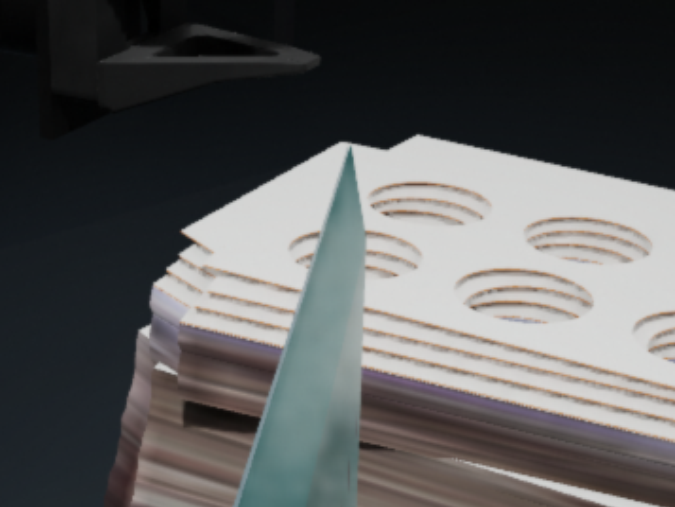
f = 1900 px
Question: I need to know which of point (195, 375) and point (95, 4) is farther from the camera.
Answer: Point (95, 4).

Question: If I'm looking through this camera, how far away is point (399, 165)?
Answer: 27.3 inches.

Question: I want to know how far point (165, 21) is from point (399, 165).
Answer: 4.8 inches.

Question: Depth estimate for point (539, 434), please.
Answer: 20.8 inches.

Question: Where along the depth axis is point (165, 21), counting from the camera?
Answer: 29.5 inches.

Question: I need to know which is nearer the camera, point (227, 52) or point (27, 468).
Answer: Point (227, 52).

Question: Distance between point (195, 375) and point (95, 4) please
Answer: 7.6 inches.

